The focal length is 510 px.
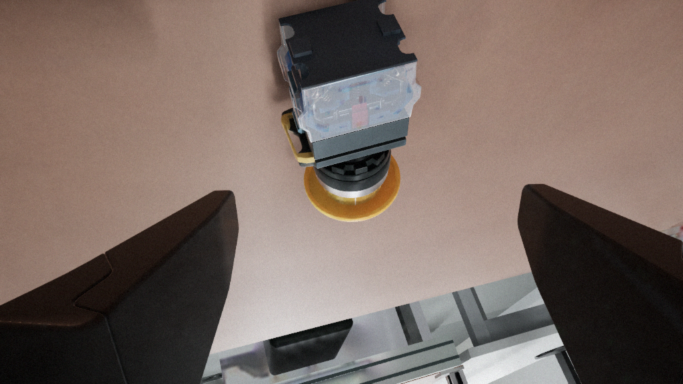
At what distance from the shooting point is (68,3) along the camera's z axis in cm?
12.7

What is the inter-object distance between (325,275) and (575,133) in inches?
7.41

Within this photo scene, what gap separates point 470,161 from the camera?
270 mm

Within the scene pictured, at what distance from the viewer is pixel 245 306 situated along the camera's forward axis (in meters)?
0.374

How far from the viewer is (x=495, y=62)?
0.200 meters

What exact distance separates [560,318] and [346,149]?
0.287ft

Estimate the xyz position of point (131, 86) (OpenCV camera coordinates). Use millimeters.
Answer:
(-65, -33, 156)

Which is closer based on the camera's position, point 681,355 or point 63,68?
point 681,355

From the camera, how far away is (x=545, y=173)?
0.315 meters

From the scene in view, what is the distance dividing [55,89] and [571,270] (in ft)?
0.475

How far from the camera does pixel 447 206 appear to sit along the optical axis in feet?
1.039

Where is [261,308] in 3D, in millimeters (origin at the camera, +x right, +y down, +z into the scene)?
(-61, 89, 390)

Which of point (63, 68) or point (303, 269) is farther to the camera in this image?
point (303, 269)

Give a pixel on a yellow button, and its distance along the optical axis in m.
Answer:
(337, 57), 0.140 m

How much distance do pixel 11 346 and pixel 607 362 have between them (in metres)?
0.081

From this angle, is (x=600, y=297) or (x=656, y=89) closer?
(x=600, y=297)

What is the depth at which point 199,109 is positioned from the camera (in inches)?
6.85

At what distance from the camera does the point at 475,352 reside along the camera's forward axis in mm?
1318
